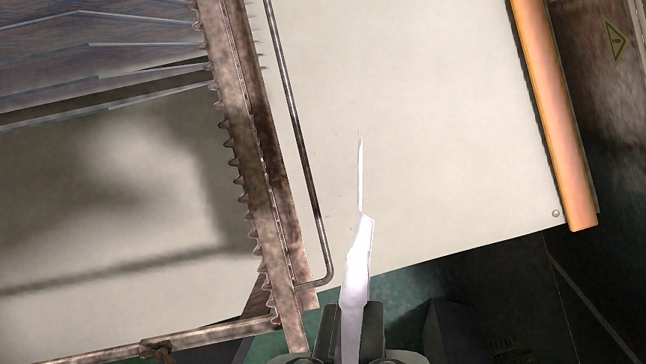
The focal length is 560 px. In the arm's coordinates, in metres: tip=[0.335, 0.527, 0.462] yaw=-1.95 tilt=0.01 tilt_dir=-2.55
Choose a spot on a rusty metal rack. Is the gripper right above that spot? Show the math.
Rusty metal rack: at (255, 117)
Where the gripper would land: (371, 133)
Offset right in the image ≈ -0.097 m
Offset up in the image ≈ 0.035 m
Image right, in the arm's axes = (cos(yaw), sin(yaw)) = (cos(-1.95), sin(-1.95)) = (-0.370, -0.929)
Image up, in the arm's axes = (-sin(yaw), cos(yaw)) = (0.929, -0.370)
Move = offset right * image right + offset up * image up = -0.097 * (-0.370, -0.929) + 0.035 * (0.929, -0.370) = (0.068, 0.077) m
Target = tip + move = (0.335, 0.527) + (0.068, 0.077) = (0.403, 0.604) m
Length of the move = sqrt(0.068^2 + 0.077^2) = 0.103 m
Lined up (within 0.02 m)? 0.103 >= 0.02, so no
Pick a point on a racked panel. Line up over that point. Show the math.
Racked panel: at (47, 89)
Where the gripper would land: (371, 133)
Offset right in the image ≈ -0.134 m
Offset up in the image ≈ 0.074 m
Image right, in the arm's axes = (cos(yaw), sin(yaw)) = (cos(-1.95), sin(-1.95)) = (-0.370, -0.929)
Image up, in the arm's axes = (-sin(yaw), cos(yaw)) = (0.929, -0.370)
Move = offset right * image right + offset up * image up = -0.134 * (-0.370, -0.929) + 0.074 * (0.929, -0.370) = (0.118, 0.097) m
Target = tip + move = (0.335, 0.527) + (0.118, 0.097) = (0.453, 0.624) m
Length of the move = sqrt(0.118^2 + 0.097^2) = 0.153 m
Lined up before moving (within 0.02 m)? 0.153 >= 0.02, so no
